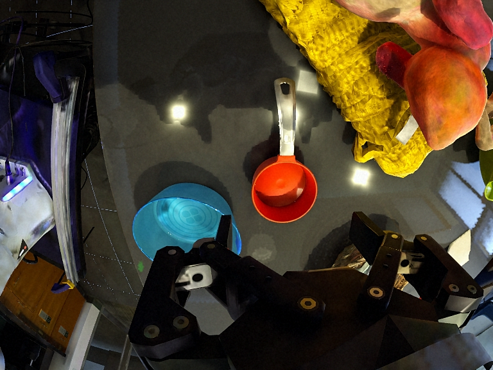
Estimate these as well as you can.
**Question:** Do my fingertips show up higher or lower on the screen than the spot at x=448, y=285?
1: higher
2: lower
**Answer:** 1: higher

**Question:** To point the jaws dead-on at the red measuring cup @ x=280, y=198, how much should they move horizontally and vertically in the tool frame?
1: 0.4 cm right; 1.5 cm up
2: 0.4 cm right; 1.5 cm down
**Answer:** 2: 0.4 cm right; 1.5 cm down

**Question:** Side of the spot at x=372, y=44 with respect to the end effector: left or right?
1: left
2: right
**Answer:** 2: right

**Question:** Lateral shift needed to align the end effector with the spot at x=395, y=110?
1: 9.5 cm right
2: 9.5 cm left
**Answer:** 1: 9.5 cm right

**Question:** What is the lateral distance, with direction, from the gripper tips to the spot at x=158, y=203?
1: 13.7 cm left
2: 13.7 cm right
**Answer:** 1: 13.7 cm left

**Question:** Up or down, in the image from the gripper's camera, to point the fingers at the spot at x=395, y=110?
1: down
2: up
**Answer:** 2: up

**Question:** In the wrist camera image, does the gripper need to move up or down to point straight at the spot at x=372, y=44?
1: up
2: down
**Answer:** 1: up

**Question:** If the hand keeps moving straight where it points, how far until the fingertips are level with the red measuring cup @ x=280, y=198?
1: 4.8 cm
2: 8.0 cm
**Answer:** 2: 8.0 cm

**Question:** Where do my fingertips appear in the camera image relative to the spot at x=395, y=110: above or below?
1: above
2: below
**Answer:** 2: below

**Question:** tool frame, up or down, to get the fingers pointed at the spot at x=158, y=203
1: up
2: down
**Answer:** 2: down

